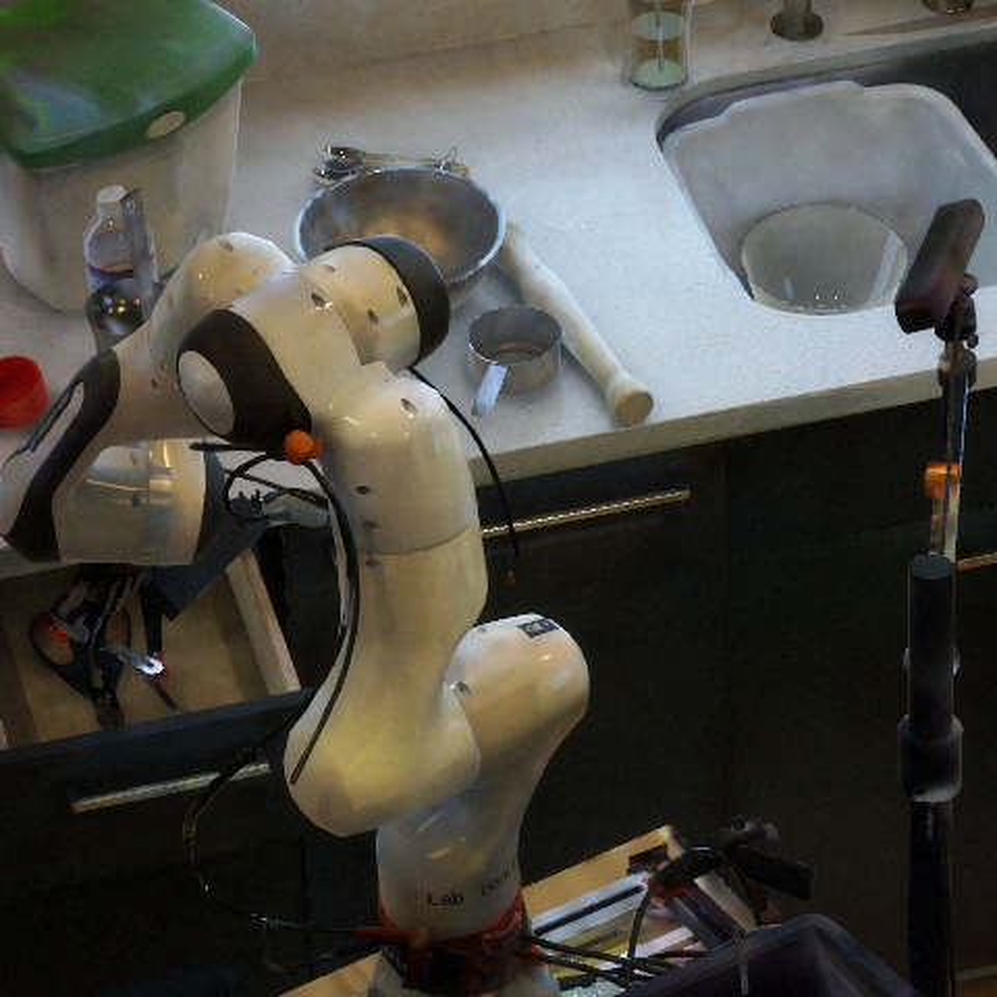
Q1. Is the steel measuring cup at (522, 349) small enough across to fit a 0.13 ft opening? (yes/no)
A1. no

